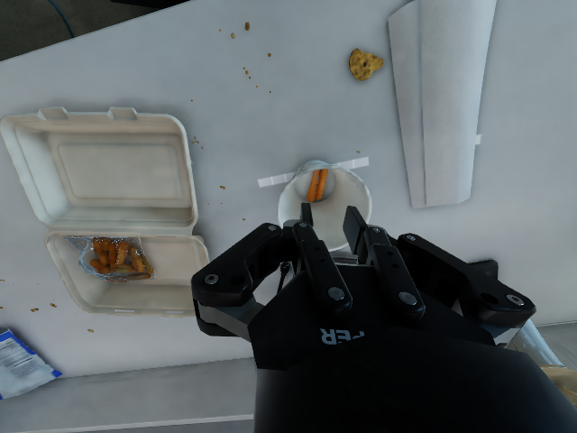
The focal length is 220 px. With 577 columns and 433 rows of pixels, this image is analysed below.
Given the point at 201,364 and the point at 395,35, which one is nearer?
the point at 395,35

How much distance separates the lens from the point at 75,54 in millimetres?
254

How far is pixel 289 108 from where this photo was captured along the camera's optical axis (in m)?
0.271

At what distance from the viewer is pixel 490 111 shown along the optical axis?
26.5cm

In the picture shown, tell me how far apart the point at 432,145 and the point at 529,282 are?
12.92 inches

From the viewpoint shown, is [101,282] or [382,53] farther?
[101,282]

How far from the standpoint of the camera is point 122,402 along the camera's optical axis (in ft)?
1.480

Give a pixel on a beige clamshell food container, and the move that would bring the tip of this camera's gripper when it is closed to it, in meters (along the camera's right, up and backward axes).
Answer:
[79,169], offset (-0.324, 0.066, -0.128)

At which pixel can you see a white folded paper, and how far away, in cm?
(455, 54), 22.7 cm

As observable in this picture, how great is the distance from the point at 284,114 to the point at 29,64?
31.3 centimetres

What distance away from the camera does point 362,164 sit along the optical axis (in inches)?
11.69

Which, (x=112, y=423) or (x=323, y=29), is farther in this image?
(x=112, y=423)

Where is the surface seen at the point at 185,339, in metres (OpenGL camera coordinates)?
(-0.222, -0.264, -0.462)

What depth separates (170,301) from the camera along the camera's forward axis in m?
0.376

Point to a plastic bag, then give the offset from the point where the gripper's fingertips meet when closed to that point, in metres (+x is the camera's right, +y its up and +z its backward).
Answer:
(123, 267), offset (-0.288, -0.080, -0.160)

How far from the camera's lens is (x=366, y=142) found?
285 mm

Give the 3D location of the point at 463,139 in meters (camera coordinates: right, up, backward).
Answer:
(0.212, 0.093, -0.260)

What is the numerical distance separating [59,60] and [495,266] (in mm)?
666

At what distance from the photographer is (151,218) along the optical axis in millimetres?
305

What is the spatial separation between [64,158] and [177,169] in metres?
0.155
